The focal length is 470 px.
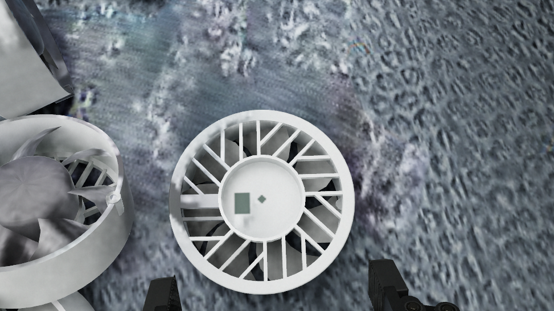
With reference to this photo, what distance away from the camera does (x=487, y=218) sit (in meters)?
0.217

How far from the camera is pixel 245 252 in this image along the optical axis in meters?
0.205

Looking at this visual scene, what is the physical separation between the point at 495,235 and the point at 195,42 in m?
0.171

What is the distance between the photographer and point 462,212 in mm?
217

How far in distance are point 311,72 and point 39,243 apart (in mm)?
143

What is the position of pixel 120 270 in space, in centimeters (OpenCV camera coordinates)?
(-6.9, 5.1, 20.7)

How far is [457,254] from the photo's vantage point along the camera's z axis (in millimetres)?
212

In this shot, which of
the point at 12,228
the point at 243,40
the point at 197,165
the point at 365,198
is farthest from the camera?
the point at 243,40

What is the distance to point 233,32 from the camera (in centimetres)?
24.1

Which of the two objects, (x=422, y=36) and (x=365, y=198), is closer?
(x=365, y=198)

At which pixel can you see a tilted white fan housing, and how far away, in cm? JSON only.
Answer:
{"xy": [11, 47], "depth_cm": 16.9}

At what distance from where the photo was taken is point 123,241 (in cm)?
19.0

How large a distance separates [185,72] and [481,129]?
14.8 cm

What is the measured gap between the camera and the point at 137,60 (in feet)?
0.771

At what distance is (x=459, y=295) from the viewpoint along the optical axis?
20.8 cm

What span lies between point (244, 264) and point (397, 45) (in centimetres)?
13.4

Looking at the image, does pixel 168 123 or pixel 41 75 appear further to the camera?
pixel 168 123

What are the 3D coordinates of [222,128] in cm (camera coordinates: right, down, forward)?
(-2.3, -1.2, 19.8)
